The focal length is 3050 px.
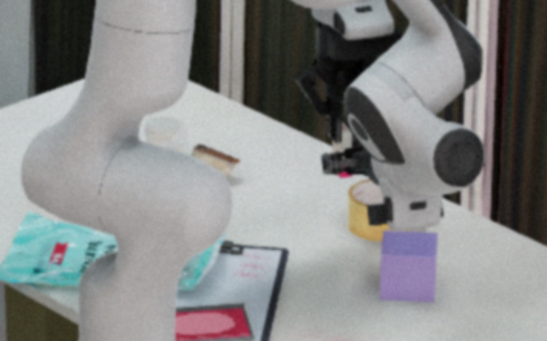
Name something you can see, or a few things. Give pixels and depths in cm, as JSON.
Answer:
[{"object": "purple cube", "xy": [400, 281], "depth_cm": 387.3}, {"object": "clipboard", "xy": [266, 330], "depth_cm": 380.9}]

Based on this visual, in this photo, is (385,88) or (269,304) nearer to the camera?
(385,88)

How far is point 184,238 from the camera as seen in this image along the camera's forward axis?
333.0cm

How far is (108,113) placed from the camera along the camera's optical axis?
3337 millimetres

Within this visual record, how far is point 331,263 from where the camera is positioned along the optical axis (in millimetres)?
3975

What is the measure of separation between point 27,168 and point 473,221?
0.867 m

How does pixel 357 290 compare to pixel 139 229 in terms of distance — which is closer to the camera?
pixel 139 229

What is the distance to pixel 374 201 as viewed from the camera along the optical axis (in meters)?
4.090

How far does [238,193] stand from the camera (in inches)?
163.24

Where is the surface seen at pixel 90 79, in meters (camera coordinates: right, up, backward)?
(-0.201, 0.100, -3.346)

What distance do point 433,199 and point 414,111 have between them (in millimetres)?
178

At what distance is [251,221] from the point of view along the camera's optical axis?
13.370 feet

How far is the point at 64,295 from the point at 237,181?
1.274ft

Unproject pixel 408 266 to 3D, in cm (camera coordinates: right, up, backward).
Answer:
(17.1, -12.1, -386.2)

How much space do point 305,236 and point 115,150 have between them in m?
0.710

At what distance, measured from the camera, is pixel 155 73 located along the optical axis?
10.872 feet

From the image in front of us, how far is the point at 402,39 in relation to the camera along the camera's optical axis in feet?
11.924

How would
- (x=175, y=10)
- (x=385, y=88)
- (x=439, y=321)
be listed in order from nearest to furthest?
(x=175, y=10)
(x=385, y=88)
(x=439, y=321)
